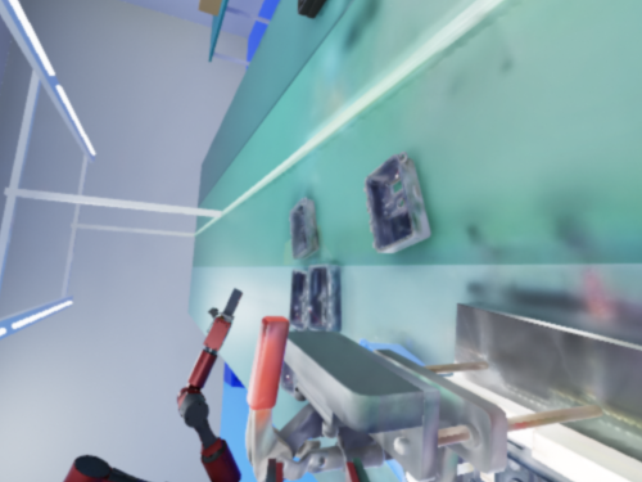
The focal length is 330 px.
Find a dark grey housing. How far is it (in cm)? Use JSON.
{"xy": [398, 232], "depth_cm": 53.1}
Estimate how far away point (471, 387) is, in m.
0.354
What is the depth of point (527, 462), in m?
0.264
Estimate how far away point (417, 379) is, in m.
0.208
